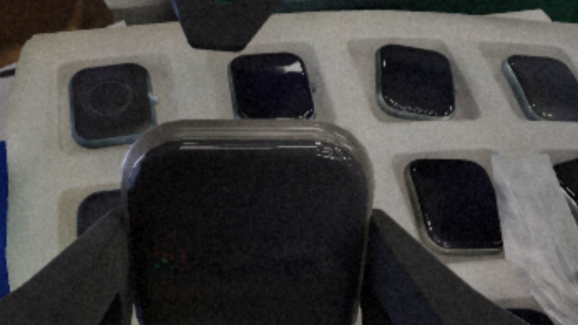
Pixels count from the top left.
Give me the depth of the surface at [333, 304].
117 mm.

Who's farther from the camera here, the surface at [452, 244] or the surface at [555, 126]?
The surface at [555, 126].

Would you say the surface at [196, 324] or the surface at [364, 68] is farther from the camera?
The surface at [364, 68].

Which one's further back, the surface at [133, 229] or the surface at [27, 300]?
The surface at [133, 229].

